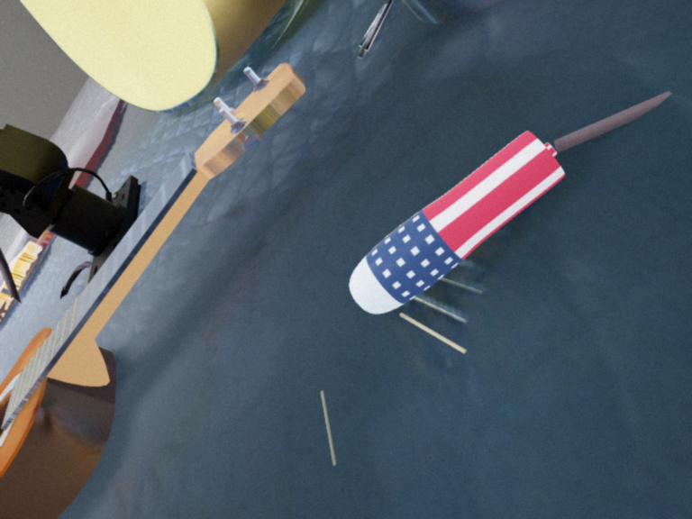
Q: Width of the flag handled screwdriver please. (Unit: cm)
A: 2.6 cm
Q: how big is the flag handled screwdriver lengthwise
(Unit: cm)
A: 9.9 cm
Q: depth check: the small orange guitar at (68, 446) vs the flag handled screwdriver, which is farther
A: the small orange guitar
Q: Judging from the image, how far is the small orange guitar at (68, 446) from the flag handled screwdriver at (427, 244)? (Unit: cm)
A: 32.5 cm
